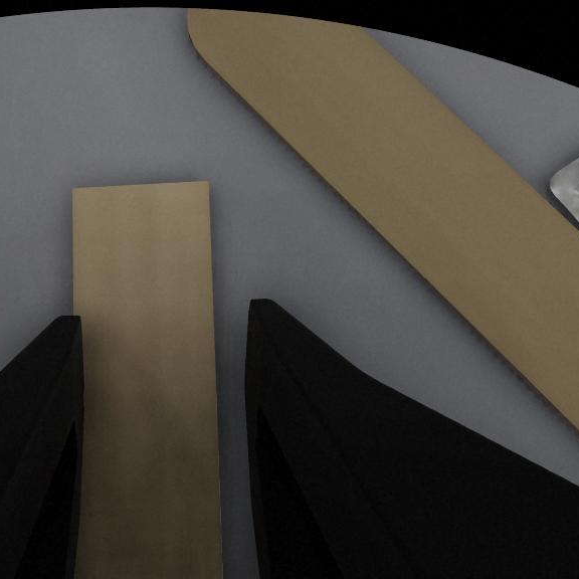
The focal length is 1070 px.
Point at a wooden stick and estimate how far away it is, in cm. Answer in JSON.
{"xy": [520, 246], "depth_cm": 14.2}
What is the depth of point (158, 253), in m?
0.146
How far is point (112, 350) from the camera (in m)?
0.144
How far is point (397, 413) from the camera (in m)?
0.090
